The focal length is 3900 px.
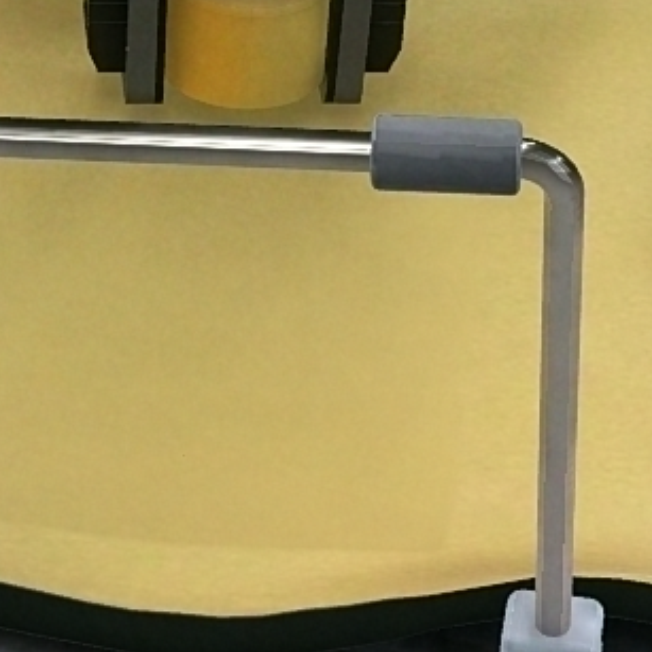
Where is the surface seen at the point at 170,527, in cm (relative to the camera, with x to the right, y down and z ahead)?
(-2.4, 3.2, 61.1)

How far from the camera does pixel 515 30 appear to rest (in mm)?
737

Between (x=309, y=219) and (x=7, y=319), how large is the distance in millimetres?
61

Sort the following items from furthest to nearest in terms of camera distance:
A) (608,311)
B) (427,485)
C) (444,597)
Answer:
(608,311) > (427,485) > (444,597)

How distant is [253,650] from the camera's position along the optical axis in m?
0.582

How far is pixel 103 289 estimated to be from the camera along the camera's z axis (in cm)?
66.2

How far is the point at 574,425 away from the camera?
50.1 centimetres

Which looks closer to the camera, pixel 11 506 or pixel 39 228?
pixel 11 506

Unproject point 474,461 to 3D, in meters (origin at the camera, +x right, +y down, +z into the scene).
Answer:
(0.024, 0.022, 0.628)

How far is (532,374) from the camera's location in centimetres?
64.9

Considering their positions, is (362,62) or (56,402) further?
(362,62)

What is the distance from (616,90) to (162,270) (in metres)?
0.104

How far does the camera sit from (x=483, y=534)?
611 mm

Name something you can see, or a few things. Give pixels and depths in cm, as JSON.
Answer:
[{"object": "wire stand", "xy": [436, 149], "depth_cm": 46.2}]

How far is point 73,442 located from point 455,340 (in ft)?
0.231

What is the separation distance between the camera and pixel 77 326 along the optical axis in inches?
25.71

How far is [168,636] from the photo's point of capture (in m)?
0.582

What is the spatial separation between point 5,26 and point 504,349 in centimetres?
13.0
